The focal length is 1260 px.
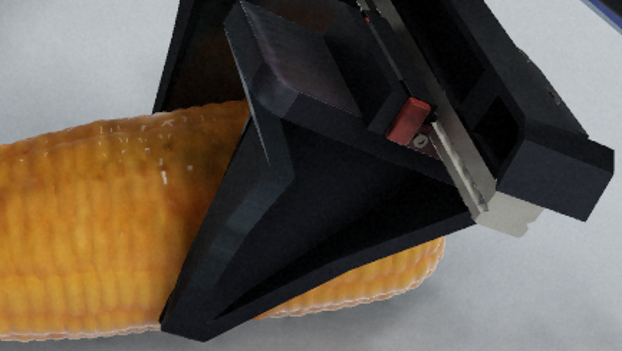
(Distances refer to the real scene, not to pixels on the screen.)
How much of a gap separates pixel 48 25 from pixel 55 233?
0.493 feet

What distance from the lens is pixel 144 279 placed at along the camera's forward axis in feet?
0.828

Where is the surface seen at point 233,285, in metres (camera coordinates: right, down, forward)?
(-0.016, 0.022, 0.252)

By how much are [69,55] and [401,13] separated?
17.6 centimetres

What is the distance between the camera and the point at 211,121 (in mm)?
263

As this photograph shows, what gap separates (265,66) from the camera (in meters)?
0.193

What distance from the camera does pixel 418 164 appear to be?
204 mm

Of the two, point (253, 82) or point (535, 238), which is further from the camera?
point (535, 238)

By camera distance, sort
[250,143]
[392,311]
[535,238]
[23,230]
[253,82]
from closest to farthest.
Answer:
1. [253,82]
2. [250,143]
3. [23,230]
4. [392,311]
5. [535,238]

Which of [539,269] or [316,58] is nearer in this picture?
[316,58]

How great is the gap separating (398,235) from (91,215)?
0.202 ft

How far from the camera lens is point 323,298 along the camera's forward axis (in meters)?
0.264

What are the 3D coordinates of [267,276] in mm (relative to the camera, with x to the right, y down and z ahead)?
(-9, 20, 252)

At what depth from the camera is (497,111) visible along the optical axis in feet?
0.603

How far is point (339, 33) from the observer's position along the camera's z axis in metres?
0.211

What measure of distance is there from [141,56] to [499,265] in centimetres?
13.1

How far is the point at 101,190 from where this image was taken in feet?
0.820

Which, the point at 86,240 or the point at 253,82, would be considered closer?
the point at 253,82

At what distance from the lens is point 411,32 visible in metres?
0.211

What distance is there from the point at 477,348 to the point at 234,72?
82 millimetres

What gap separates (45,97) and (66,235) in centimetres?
11.2

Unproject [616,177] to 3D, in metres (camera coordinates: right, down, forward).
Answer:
(0.081, 0.001, 0.332)

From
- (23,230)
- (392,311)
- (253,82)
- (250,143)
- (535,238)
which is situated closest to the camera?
(253,82)
